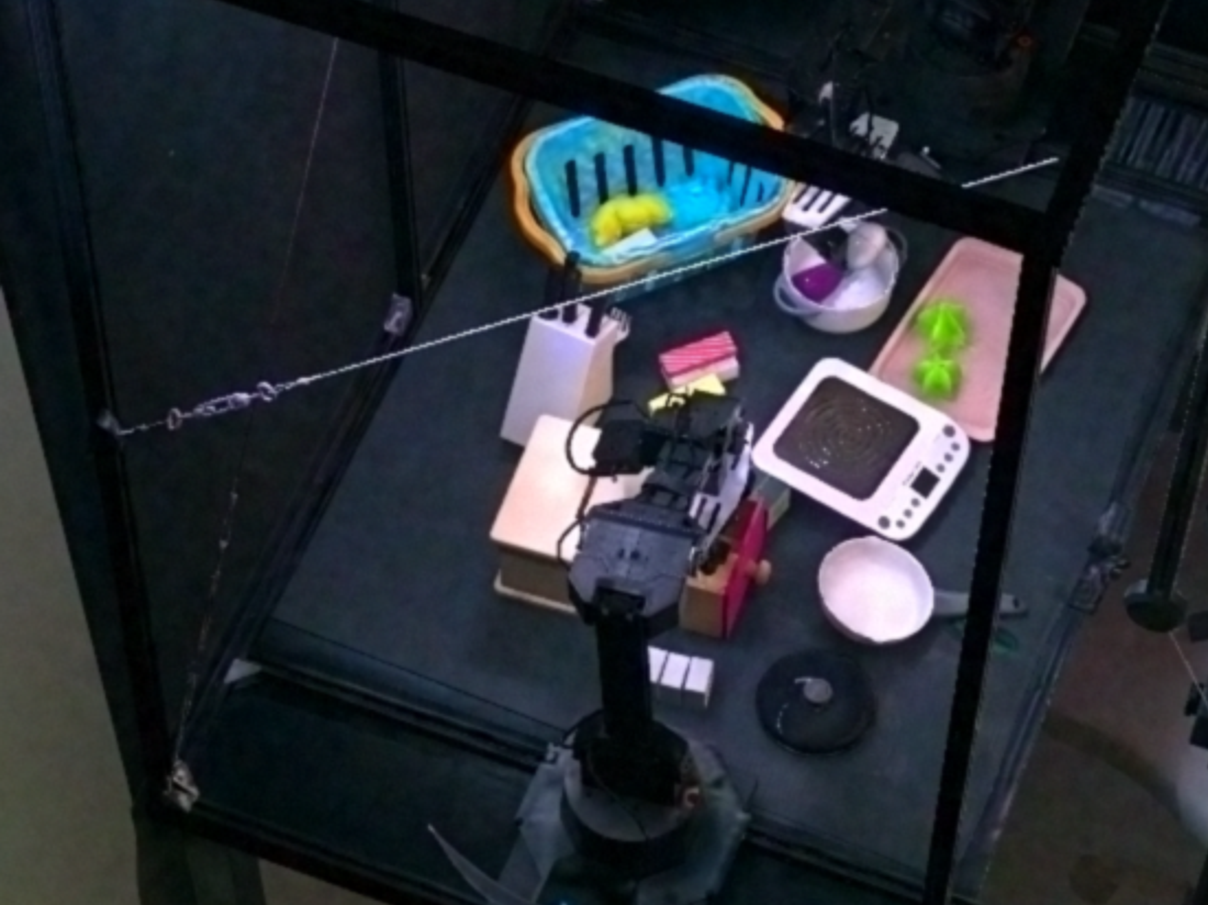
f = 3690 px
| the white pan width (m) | 0.1 |
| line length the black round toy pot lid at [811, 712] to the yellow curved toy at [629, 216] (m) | 0.6 |
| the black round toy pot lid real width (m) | 0.1 |
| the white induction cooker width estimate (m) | 0.2 |
